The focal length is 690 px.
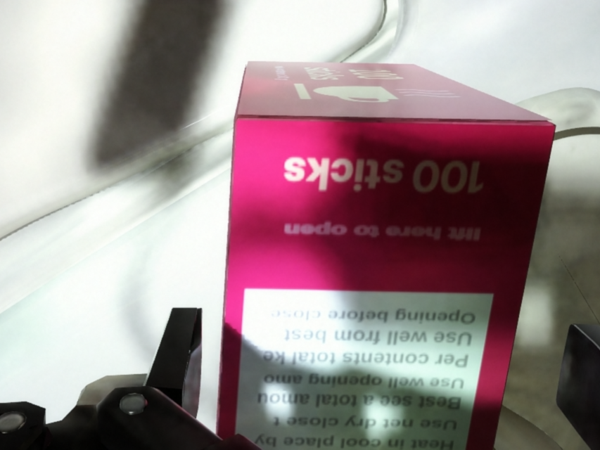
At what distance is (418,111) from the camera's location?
157 millimetres

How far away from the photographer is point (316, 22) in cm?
30.3

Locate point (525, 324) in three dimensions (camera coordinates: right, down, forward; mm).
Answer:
(100, 44, 309)

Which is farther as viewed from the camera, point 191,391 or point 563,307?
point 563,307

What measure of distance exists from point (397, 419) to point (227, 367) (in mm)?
44

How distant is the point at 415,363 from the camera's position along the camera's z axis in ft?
0.54

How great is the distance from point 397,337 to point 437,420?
25 millimetres

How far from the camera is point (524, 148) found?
14.9 centimetres

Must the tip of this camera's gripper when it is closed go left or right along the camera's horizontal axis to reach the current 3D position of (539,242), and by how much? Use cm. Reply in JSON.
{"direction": "right", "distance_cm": 8.4}

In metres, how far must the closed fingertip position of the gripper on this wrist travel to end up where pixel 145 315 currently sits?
0.16

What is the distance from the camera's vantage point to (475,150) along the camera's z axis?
0.490 feet

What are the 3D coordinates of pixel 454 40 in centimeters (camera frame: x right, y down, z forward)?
(6.5, -7.7, 29.0)

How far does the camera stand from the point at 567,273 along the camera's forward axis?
303 millimetres

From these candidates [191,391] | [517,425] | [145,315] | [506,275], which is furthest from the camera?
[517,425]

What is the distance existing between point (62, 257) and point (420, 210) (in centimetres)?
21.4

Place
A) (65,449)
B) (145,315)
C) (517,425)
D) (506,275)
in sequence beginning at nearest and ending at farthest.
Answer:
(65,449)
(506,275)
(145,315)
(517,425)

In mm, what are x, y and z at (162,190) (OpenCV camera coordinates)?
(-63, -16, 313)

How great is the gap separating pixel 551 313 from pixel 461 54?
121mm

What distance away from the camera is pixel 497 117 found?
5.98 inches

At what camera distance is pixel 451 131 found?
0.15m

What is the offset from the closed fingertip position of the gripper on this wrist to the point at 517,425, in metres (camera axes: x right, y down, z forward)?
(0.084, 0.069, 0.156)

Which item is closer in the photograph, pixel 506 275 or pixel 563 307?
pixel 506 275

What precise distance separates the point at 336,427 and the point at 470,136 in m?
0.08

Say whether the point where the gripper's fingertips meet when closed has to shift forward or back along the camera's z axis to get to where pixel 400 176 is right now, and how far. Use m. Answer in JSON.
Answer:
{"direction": "back", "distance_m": 0.022}

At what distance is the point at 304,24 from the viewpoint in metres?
0.30

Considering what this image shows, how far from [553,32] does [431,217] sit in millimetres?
171

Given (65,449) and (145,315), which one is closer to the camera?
(65,449)
